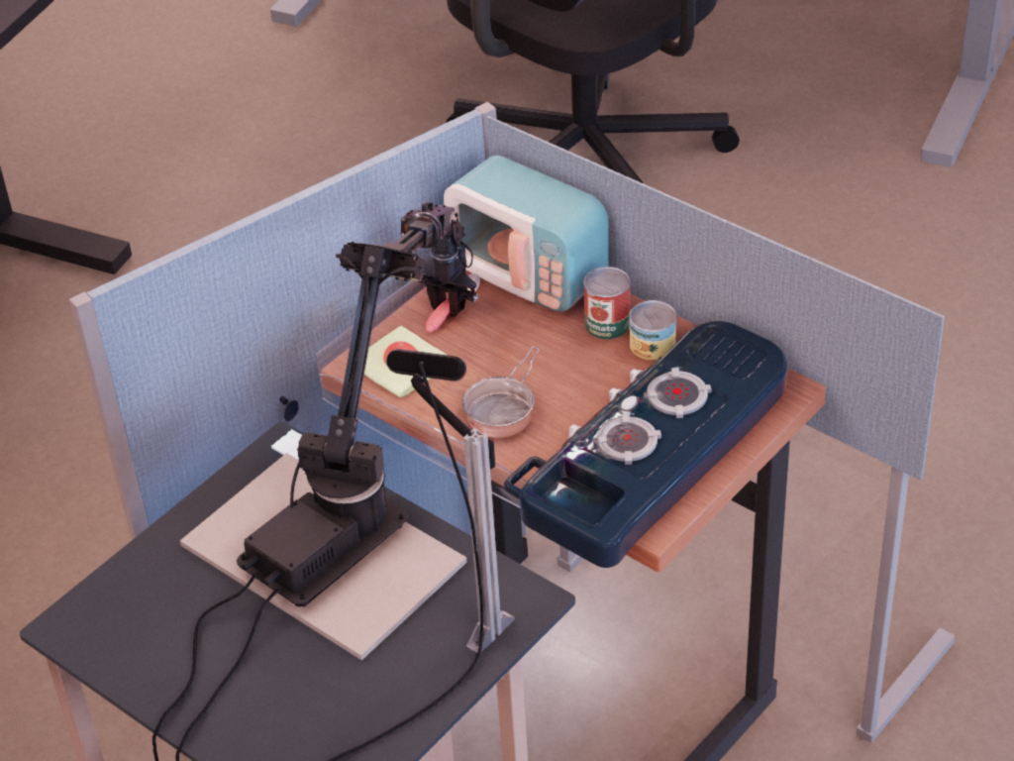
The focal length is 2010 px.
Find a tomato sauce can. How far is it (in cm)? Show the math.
Location: (610, 320)
Opposite edges: (606, 266), (606, 338)
Span in the image = 338 − 266 = 72 px
True span ≈ 10.3 cm
Depth = focal length × true span / span in the image = 2010 × 10.3 / 72 = 287.5 cm
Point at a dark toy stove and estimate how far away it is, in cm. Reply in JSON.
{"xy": [667, 416], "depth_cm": 270.7}
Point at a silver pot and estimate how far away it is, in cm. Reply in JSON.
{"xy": [505, 397], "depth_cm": 280.5}
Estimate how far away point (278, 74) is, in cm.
470.0
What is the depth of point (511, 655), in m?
2.48
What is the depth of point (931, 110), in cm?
448.0
